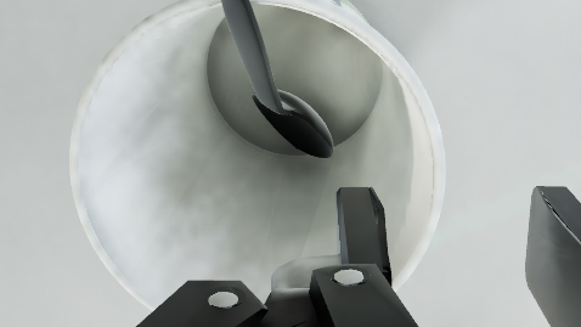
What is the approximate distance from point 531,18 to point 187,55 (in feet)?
0.387

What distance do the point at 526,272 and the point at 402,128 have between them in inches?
2.93

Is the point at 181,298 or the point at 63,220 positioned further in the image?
the point at 63,220

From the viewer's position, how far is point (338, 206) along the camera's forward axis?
0.161m

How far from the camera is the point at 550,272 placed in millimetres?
156

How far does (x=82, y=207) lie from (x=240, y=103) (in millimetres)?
104

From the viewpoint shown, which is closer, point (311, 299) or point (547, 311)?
point (311, 299)

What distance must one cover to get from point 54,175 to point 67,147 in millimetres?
13

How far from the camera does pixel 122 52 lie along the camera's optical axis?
0.191m

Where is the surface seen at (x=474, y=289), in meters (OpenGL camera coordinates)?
(0.071, -0.048, -0.326)

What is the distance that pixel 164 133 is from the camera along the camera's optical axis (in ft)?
0.835

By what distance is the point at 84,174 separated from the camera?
0.203 meters

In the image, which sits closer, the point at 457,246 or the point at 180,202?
the point at 180,202

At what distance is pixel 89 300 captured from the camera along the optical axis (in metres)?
0.345

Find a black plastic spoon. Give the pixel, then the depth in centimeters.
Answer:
(259, 71), 21.2 centimeters

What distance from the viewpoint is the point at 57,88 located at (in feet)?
1.034

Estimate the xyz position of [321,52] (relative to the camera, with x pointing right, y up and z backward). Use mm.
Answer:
(11, 38, -289)

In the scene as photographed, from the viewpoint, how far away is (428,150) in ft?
0.630
